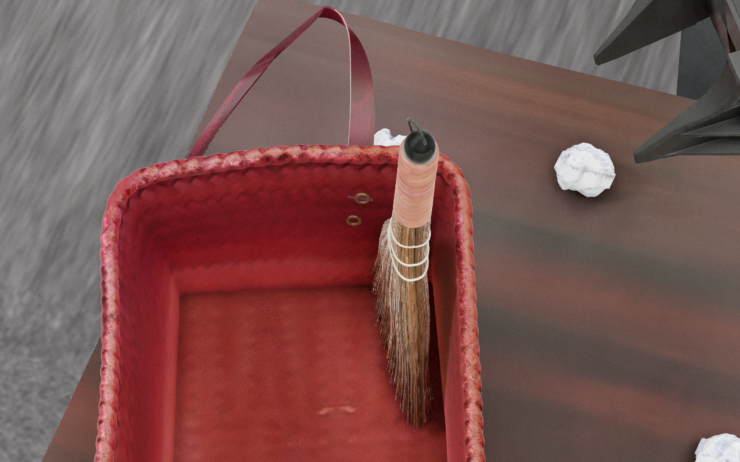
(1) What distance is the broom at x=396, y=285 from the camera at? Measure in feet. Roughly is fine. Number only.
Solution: 5
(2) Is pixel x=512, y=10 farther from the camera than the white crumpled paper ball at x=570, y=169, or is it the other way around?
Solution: pixel x=512, y=10
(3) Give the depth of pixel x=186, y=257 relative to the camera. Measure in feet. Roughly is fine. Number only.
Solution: 5
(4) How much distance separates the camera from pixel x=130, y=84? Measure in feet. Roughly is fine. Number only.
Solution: 9
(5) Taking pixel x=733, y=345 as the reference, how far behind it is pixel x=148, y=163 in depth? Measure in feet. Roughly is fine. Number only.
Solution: 3
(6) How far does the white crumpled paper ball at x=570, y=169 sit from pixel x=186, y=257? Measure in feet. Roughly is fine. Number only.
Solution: 1
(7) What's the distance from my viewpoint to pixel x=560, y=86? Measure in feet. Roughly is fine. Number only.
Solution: 6
